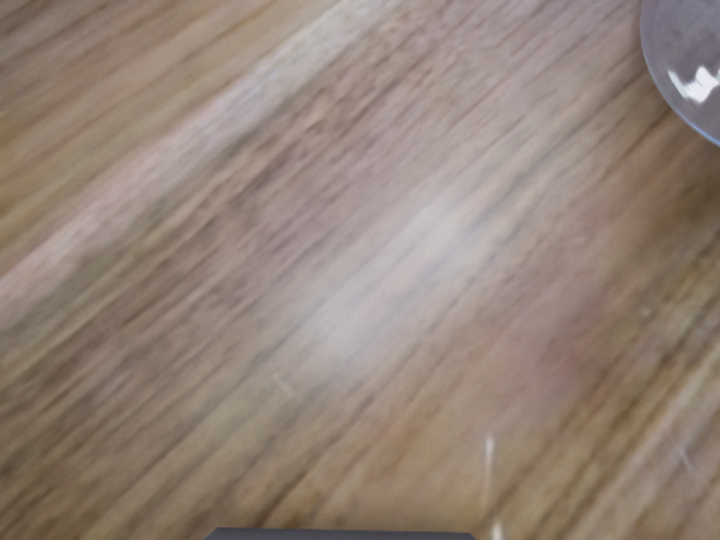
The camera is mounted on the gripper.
Operator: Between point [453, 478] and point [488, 342], how far is it? Use millimetres. Just the number.
Robot: 31
Operator: How far is point [89, 373] to point [184, 322]? Use millimetres. Just the number.
Robot: 23
Operator: What's the camera depth reading for point [89, 373]? Use millimetres. Just the number.
Robot: 128
